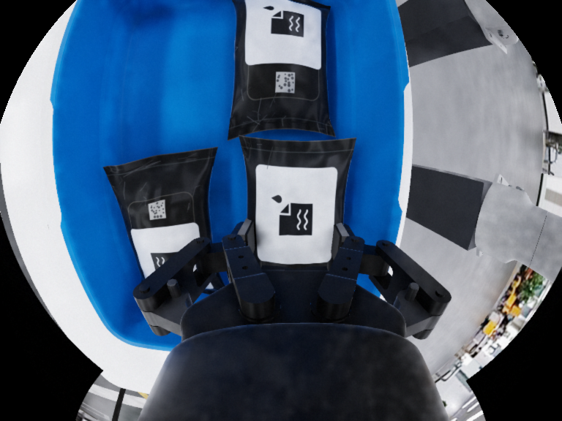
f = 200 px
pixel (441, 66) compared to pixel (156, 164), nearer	Pixel (156, 164)
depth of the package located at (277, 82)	119 mm
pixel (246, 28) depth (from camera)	102 mm
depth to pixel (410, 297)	70 mm
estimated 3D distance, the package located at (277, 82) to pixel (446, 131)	1764 mm
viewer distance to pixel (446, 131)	1152 mm
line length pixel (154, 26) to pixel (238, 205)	194 mm
